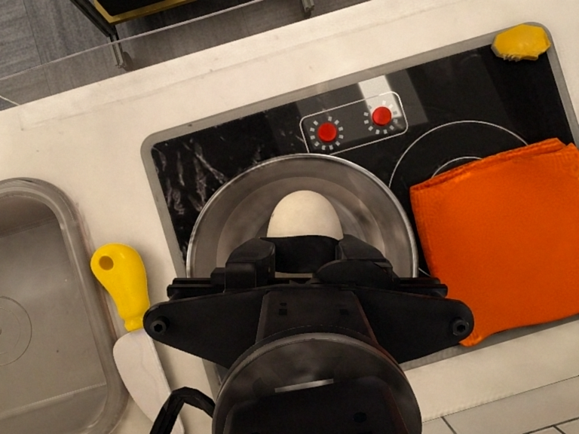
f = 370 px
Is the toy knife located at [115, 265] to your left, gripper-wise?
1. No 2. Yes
2
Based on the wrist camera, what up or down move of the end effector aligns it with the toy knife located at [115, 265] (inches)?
Down 0.8 inches
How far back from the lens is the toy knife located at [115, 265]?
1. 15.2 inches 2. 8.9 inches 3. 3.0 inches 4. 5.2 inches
2
